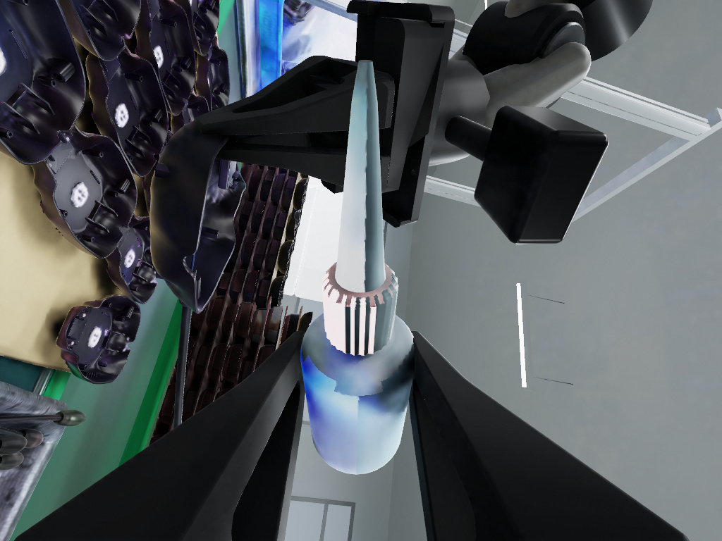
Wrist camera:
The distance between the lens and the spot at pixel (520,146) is 13 cm.
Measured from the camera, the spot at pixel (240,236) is 97 cm away.
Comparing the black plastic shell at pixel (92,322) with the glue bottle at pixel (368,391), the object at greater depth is the black plastic shell.
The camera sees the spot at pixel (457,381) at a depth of 8 cm.
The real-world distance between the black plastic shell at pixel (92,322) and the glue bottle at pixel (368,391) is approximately 41 cm.
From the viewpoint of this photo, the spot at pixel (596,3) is 20 cm away.
